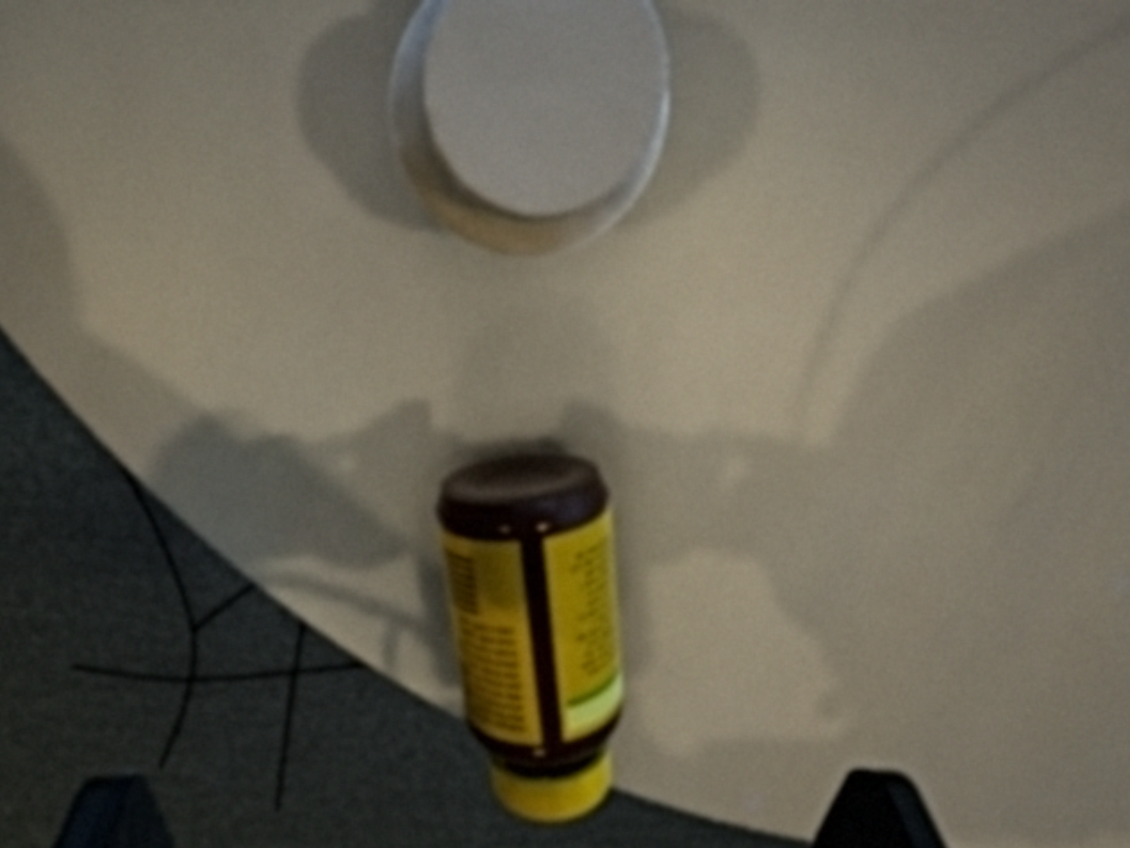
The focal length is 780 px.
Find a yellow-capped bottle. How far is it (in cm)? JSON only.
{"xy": [531, 597], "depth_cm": 20.8}
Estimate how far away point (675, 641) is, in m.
0.270
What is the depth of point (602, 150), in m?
0.128
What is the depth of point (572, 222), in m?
0.155
